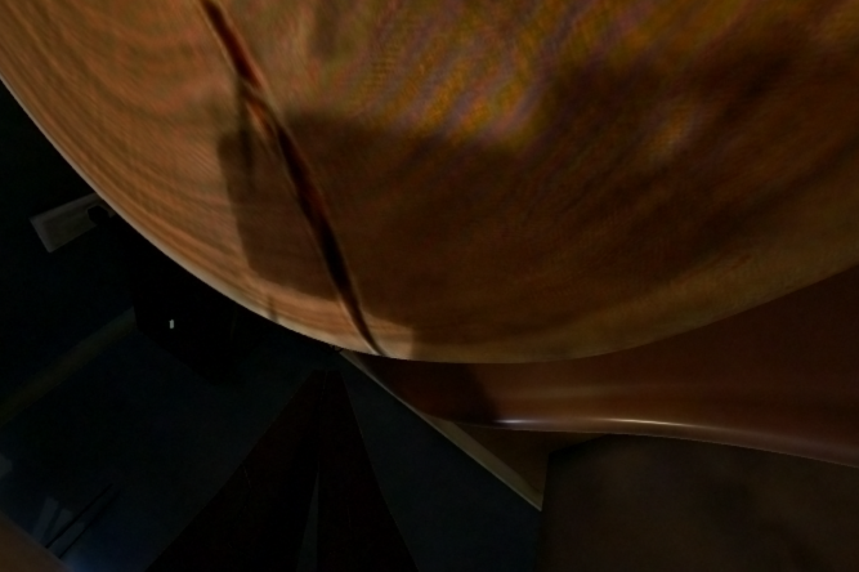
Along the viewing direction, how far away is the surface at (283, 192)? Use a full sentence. Measured from the camera, the surface at (283, 192) is 13.4 cm away.
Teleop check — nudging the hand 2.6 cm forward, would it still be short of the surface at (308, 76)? yes
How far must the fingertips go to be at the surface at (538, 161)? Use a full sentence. The distance from the fingertips to the surface at (538, 161) is 8.3 cm.
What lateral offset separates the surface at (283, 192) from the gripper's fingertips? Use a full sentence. The left-right offset of the surface at (283, 192) with respect to the end effector is 1.9 cm to the left.
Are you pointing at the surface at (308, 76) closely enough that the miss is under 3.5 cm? no
